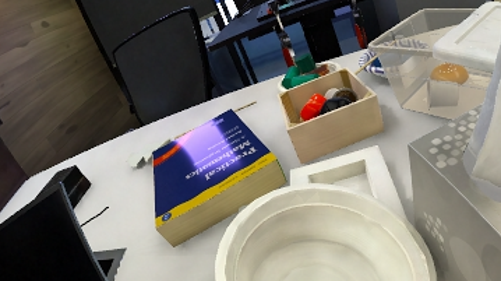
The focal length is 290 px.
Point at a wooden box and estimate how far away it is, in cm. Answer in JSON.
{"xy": [321, 134], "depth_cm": 39.4}
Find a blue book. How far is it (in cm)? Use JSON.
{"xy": [229, 150], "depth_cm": 43.5}
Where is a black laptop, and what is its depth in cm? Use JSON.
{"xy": [31, 271], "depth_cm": 18.2}
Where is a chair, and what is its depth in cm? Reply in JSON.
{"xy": [161, 52], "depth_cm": 99.9}
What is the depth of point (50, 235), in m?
0.193
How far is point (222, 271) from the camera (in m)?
0.163
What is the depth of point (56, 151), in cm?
152.6
